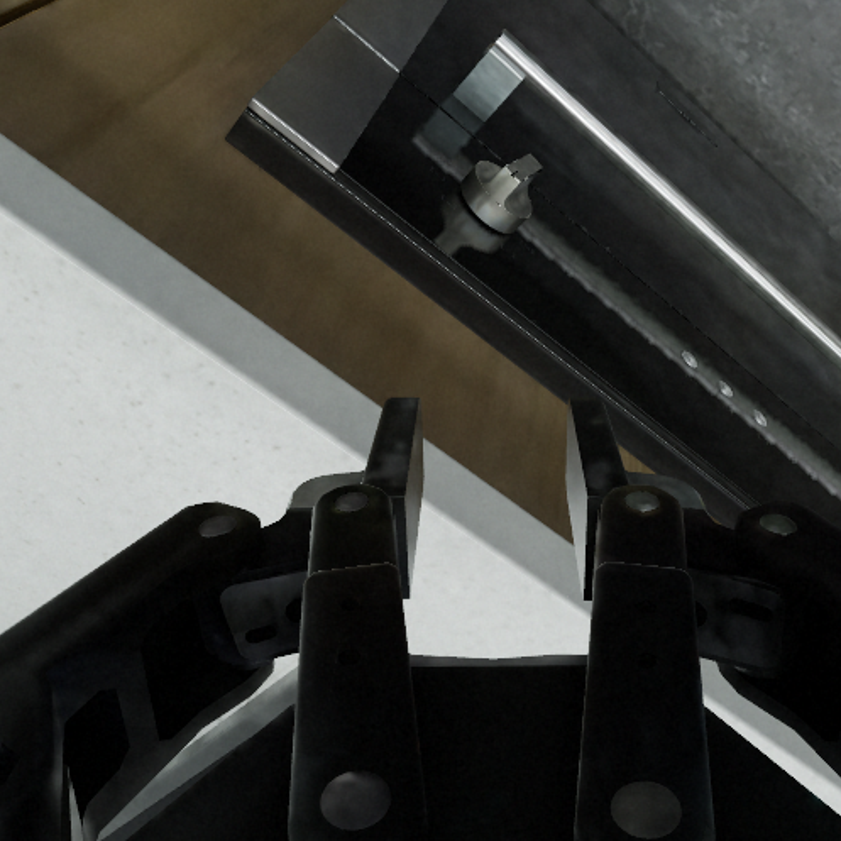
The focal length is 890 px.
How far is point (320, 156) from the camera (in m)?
0.378
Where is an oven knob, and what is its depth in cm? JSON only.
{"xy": [496, 193], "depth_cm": 42.8}
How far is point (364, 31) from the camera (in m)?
0.483
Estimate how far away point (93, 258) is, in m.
0.264
